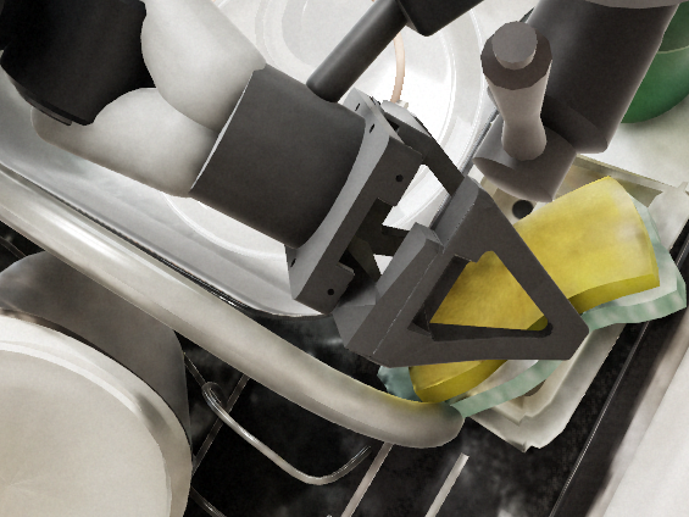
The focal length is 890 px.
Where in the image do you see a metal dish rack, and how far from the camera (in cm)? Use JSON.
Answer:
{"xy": [287, 371], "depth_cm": 30.6}

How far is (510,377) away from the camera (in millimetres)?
339

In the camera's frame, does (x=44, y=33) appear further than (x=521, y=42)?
Yes

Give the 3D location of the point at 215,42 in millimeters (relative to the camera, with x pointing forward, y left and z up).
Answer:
(307, 44, 74)

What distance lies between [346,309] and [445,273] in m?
0.035

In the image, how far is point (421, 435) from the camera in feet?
1.084

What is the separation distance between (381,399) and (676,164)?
156 mm

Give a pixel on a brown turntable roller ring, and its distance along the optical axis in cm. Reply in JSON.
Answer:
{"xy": [401, 73], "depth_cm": 59.0}

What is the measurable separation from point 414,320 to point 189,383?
0.664ft

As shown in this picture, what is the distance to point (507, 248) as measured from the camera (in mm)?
290

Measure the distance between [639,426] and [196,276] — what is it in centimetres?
25.5

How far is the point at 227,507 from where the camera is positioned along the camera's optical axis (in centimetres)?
44.5

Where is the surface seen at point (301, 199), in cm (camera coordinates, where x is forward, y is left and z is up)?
(31.2, 1.5, 2.1)

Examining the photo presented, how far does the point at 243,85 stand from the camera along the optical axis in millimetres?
306

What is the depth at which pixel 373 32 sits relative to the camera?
0.315m

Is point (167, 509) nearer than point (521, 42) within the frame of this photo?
No

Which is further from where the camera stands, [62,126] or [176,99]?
[62,126]

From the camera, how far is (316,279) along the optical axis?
298mm

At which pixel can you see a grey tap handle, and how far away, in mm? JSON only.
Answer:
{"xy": [518, 77], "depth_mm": 156}

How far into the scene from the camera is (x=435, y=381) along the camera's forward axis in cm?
34.7
